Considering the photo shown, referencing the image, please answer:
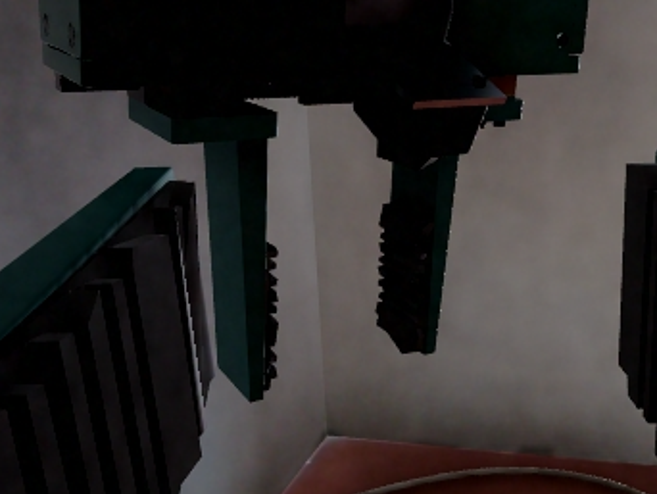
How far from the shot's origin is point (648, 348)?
7.1 centimetres

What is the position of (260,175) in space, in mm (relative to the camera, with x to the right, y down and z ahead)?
(-17, -19, 204)

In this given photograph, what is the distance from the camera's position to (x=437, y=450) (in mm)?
487

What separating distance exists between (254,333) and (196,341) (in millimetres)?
138

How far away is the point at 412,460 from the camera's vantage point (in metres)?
0.479

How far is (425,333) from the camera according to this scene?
0.250 m

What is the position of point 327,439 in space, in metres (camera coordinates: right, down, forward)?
(0.001, 0.121, 0.515)

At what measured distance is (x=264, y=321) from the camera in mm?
218

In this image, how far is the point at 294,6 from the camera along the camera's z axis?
18.3cm

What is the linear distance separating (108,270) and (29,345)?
0.012m

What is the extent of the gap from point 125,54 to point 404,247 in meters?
0.111

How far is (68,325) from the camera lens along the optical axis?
54 mm

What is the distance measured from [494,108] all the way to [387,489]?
278 mm

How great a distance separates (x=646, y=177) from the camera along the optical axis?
0.225 ft

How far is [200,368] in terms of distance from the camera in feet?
0.273

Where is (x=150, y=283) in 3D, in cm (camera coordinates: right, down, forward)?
(-1.4, 0.3, 6.5)
